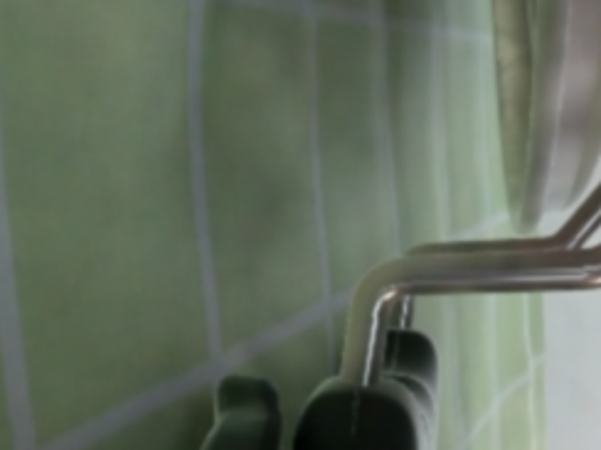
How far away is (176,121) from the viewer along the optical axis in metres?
0.120

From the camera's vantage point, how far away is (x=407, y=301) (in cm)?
16.9

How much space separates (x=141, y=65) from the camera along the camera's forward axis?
4.40 inches

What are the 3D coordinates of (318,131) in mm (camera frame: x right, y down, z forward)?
(3, -15, 163)

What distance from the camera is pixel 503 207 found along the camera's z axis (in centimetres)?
28.7

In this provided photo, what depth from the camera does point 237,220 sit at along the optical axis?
0.135 meters

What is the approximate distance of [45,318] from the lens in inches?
3.74

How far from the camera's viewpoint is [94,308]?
0.337 feet

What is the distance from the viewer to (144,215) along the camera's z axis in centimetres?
11.2

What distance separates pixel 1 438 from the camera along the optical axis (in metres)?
0.089
